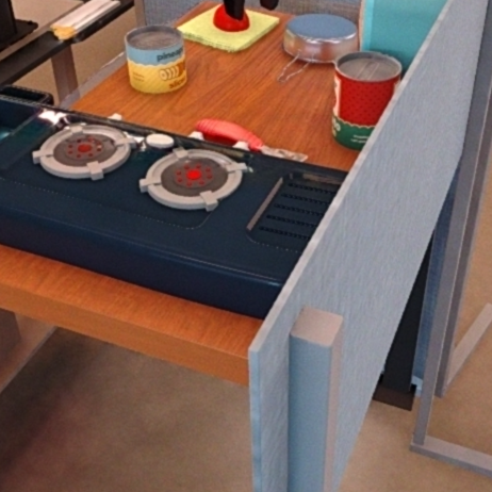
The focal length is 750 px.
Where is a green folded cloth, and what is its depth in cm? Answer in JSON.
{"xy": [200, 32], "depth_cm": 97.4}
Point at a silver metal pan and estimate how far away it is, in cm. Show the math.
Position in the image: (341, 38)
Opposite edges: (284, 51), (354, 24)
Size in pixels = √((354 - 284)² + (51 - 24)²) = 75 px
Actual size ≈ 9.6 cm
Depth = focal length · actual size / size in pixels = 750 · 9.6 / 75 = 96.0 cm
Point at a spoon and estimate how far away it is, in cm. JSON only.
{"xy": [229, 129], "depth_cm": 76.2}
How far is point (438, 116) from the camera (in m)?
0.64
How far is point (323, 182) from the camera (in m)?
0.65
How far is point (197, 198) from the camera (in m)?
0.62
